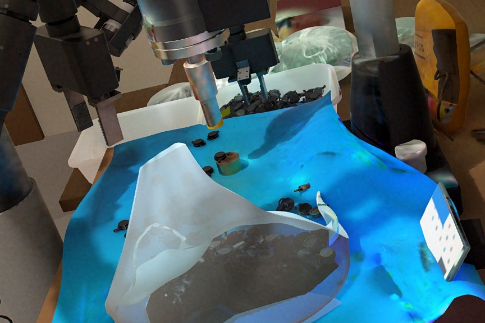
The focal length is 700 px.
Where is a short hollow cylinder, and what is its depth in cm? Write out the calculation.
Pixel: (233, 166)
Edge pixels: (217, 167), (240, 160)
Size in the image = sqrt((240 - 217)^2 + (167 - 160)^2) = 24 px
Real size: about 4.6 cm
Distance = focal length * real size / size in the image = 700 * 4.6 / 24 = 134.2 cm
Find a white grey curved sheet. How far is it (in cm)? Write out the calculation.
Pixel: (212, 255)
Edge pixels: (128, 227), (344, 283)
Size in the image = sqrt((344 - 128)^2 + (283 - 227)^2) = 223 px
Real size: about 30.6 cm
Distance = focal length * real size / size in the image = 700 * 30.6 / 223 = 96.1 cm
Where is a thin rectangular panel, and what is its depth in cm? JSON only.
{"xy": [445, 252], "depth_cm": 91.7}
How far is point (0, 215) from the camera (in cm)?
146.1
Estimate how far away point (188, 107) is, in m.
1.794
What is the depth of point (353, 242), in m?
1.068
